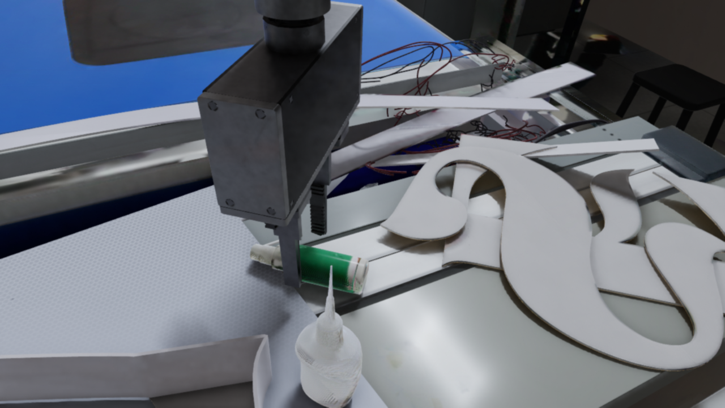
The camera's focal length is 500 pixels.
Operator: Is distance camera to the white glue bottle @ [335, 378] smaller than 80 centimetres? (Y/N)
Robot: Y
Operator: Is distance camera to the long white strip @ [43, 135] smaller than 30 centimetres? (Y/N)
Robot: N
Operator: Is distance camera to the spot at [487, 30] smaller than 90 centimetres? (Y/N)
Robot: N
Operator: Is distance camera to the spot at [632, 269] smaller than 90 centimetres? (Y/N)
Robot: Y
